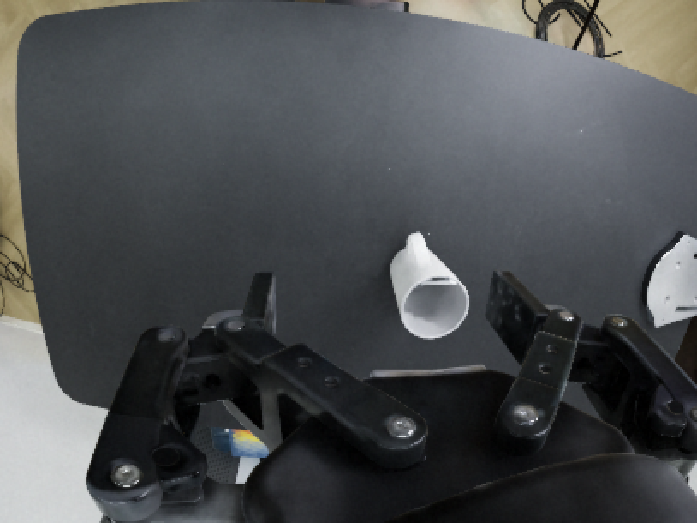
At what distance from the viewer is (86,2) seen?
101.3cm

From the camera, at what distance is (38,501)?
0.75 m

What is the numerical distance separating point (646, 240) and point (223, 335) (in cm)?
77.4

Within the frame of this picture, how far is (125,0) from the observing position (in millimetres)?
1032

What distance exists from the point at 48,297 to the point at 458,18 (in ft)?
4.31

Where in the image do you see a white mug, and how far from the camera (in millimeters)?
(413, 299), 589 millimeters

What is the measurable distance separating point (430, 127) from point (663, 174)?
17.58 inches

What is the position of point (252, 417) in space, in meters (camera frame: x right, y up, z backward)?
(-0.026, -0.043, -0.107)

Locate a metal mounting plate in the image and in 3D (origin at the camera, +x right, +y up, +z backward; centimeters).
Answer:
[672, 282], at (62.1, -4.7, -64.2)

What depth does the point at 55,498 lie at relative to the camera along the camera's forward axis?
78.5 cm

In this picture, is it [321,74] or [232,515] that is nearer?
[232,515]

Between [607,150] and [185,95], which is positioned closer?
[185,95]

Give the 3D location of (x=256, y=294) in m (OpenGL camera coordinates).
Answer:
(-0.030, -0.011, -0.134)

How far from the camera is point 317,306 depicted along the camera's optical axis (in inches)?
24.55

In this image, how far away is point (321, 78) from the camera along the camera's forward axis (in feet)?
1.66

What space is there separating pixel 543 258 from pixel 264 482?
0.65m

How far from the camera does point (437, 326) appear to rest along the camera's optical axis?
52.3cm

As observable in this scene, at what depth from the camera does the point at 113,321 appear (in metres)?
0.61

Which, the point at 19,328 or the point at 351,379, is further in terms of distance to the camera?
the point at 19,328
